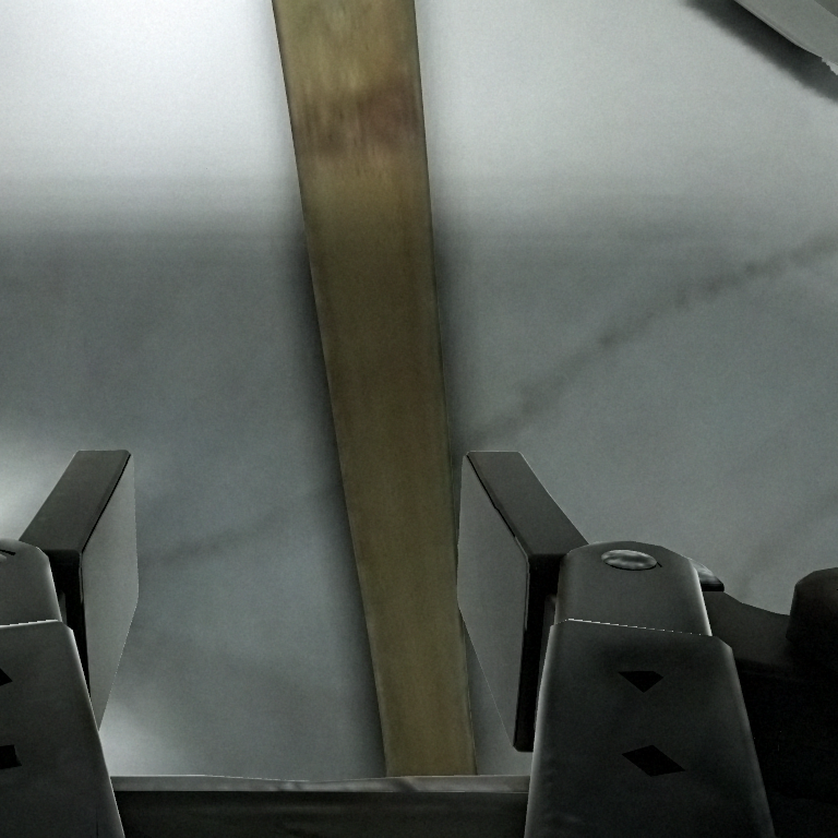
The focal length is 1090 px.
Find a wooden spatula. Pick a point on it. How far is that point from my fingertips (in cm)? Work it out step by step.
Where the fingertips would meet: at (296, 517), depth ≈ 14.3 cm
Wooden spatula: at (356, 222), depth ≈ 19.9 cm
Forward = object depth − fingertip depth = 19.9 − 14.3 = 5.6 cm
Right of the fingertips ≈ 1.2 cm
Down from the fingertips ≈ -4.9 cm
Straight-line distance = √(forward² + right² + down²) = √(5.6² + 1.2² + (-4.9)²) = 7.5 cm
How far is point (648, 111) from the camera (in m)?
0.204
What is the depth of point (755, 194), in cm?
20.8
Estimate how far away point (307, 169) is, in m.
0.196
